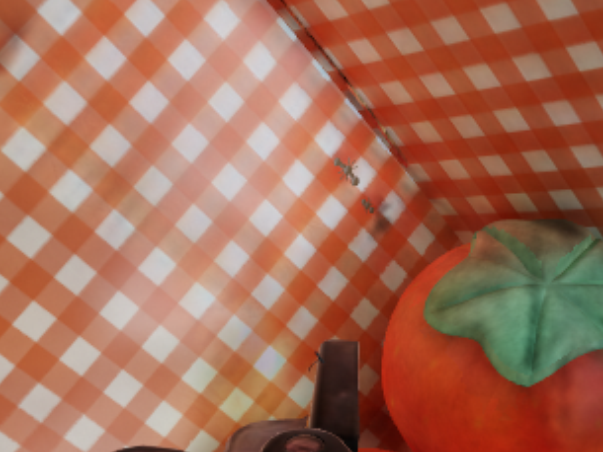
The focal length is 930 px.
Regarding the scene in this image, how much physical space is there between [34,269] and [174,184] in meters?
0.029

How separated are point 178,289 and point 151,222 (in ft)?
0.046

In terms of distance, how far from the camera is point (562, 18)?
0.140 metres

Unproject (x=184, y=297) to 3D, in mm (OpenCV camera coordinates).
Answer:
(-22, 13, 175)

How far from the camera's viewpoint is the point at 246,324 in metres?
0.182

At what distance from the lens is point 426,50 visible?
16.1 cm

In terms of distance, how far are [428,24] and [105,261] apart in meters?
0.070

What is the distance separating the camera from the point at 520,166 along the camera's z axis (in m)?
0.173

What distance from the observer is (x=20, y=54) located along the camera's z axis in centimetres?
15.4

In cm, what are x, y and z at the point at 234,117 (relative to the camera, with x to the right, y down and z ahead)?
(-1.2, -2.0, 17.4)

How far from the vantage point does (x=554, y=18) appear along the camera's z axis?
0.461ft

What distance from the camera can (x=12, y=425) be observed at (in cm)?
16.3

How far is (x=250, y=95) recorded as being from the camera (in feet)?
0.575

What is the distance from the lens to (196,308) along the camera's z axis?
177mm

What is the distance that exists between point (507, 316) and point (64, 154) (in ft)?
0.263

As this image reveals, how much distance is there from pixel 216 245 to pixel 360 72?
43 millimetres

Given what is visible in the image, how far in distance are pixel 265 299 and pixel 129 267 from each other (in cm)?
2.9

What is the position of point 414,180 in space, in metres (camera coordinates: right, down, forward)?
(0.024, -0.010, 0.196)
